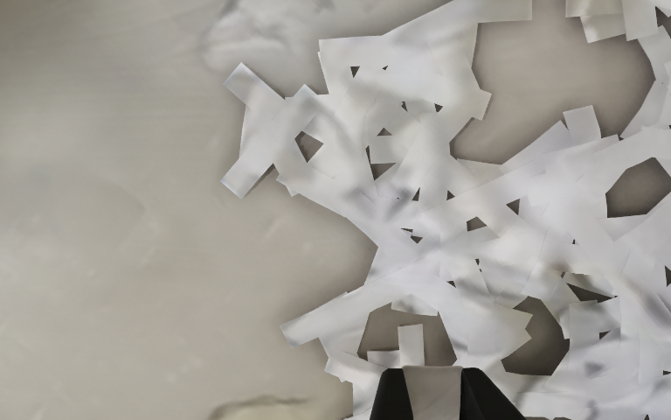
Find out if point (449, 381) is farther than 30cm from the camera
no
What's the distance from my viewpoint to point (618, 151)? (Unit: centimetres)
15.3cm
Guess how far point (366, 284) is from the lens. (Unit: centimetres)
16.1cm
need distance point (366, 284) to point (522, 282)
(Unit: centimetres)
3.3cm
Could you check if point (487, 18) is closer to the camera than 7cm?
no
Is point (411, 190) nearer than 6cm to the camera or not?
no
